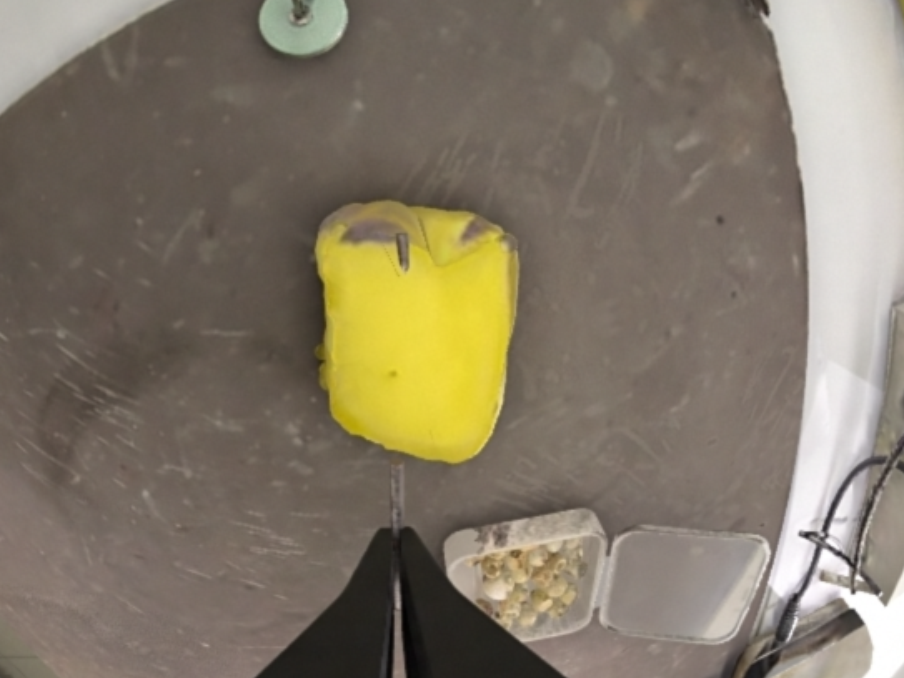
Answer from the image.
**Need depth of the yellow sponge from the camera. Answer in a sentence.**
Its depth is about 12 cm.

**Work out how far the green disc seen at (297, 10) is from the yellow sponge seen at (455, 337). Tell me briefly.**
Just about 9 cm.

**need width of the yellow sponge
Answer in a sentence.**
My estimate is 5 cm.

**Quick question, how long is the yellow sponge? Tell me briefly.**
Somewhere around 6 cm.

